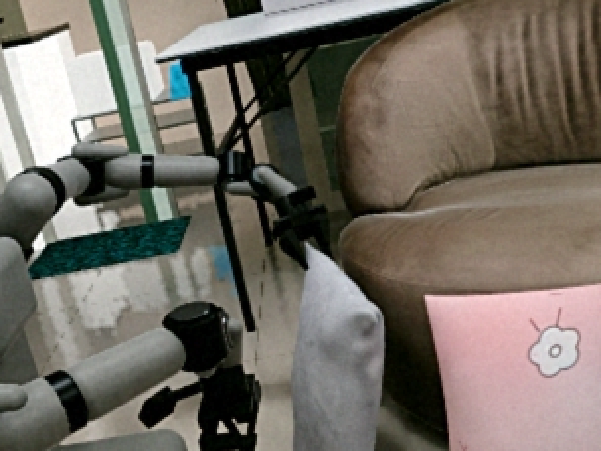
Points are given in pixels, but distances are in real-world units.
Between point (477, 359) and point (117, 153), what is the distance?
74.1 cm

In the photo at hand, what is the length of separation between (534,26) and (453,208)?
1.560ft

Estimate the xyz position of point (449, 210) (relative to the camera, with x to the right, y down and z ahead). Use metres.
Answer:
(0.270, -0.027, 1.615)

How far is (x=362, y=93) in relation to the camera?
1796 millimetres

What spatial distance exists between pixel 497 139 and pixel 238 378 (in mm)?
1012

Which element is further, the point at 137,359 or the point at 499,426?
the point at 499,426

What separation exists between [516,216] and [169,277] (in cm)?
158.4

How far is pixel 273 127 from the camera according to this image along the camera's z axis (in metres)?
3.334

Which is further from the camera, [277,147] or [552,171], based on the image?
[277,147]

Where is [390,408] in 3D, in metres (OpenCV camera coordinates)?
(0.184, 0.377, 1.825)

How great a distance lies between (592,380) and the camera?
1.241 m

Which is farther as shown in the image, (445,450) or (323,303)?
(445,450)

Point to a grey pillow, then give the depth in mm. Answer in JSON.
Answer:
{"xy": [333, 438], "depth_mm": 1419}

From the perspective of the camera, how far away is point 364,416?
1.407m

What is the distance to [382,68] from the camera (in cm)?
183.2

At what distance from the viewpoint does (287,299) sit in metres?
2.480

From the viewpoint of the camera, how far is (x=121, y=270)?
3022mm

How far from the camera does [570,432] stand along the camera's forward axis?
4.090ft
